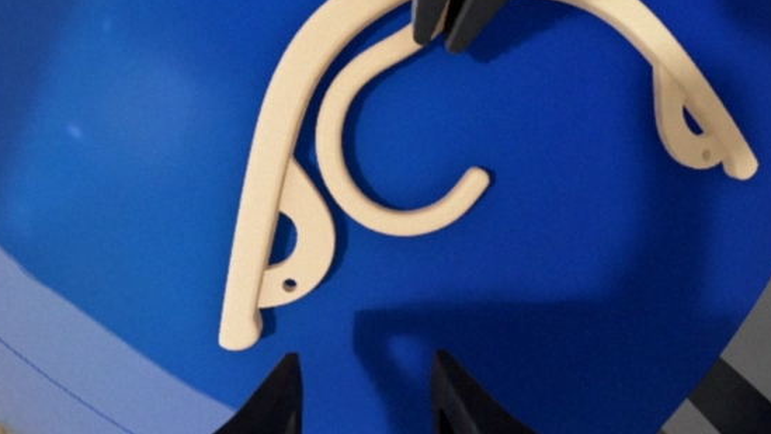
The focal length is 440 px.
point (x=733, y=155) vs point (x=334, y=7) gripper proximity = point (x=334, y=7)
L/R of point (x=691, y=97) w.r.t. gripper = right
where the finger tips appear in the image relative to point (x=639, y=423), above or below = above
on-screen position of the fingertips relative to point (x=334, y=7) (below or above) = below
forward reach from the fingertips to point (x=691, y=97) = 4 cm
